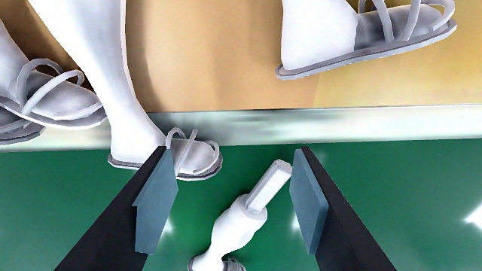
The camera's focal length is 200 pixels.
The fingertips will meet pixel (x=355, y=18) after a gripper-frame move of 2 in right, 3 in up and 1 in forward.
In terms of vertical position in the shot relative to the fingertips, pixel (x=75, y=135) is further up.
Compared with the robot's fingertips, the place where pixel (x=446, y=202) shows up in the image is lower.
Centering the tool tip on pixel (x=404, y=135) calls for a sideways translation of 6 in right.
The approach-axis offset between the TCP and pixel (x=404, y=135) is 3 in.
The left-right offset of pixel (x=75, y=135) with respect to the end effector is 5 in left.
